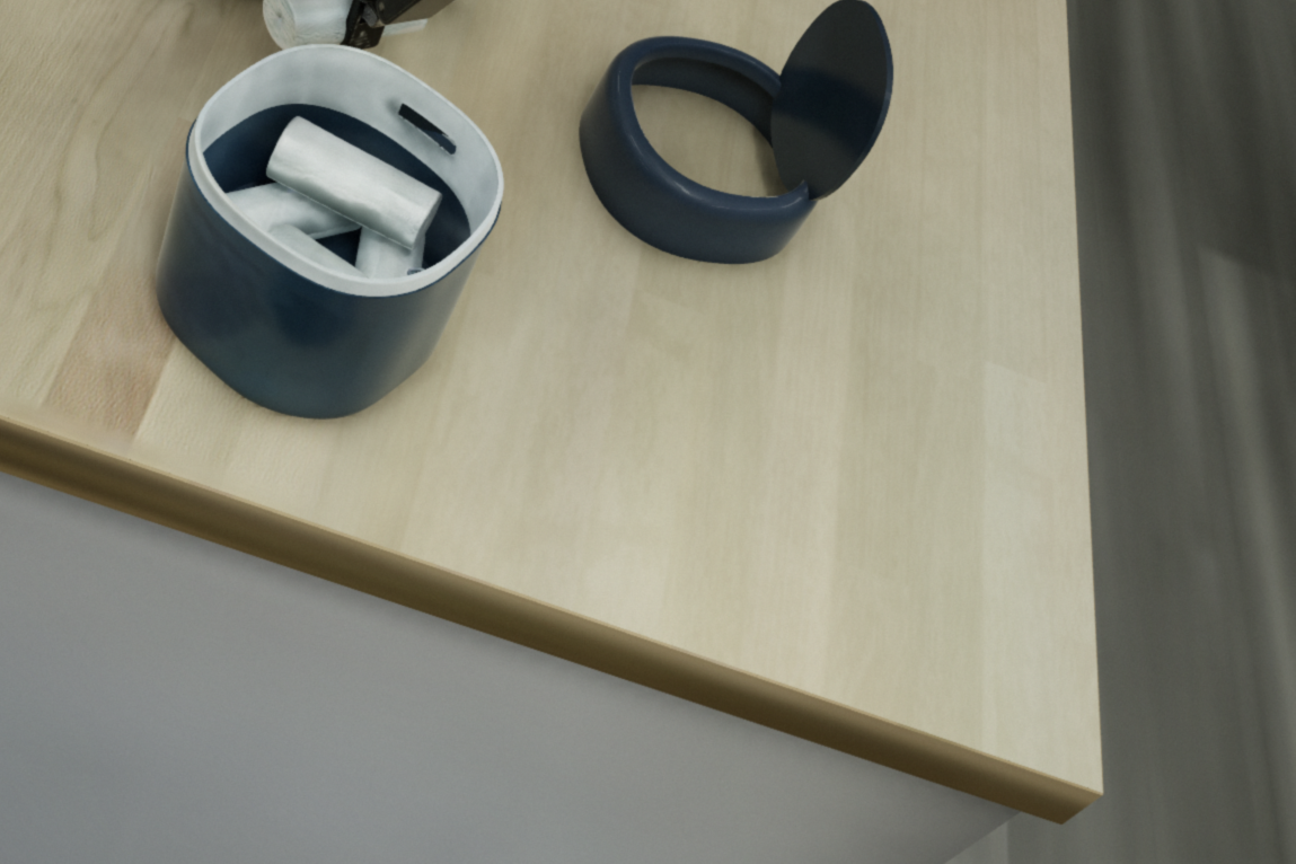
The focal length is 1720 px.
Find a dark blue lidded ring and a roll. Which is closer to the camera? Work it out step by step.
Dark blue lidded ring: at (820, 100), depth ≈ 95.5 cm
Roll: at (395, 196), depth ≈ 81.4 cm
Depths: 81.4 < 95.5
Closer: roll
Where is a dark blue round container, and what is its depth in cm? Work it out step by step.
Pixel: (289, 315)
Opposite edges: (239, 393), (395, 64)
Size in the image = √((395 - 239)² + (393 - 64)²) = 364 px
Actual size ≈ 17.1 cm
Depth = focal length · actual size / size in the image = 1720 · 17.1 / 364 = 80.8 cm
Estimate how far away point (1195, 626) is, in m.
2.132
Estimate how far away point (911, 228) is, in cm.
103.5
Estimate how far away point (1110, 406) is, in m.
2.322
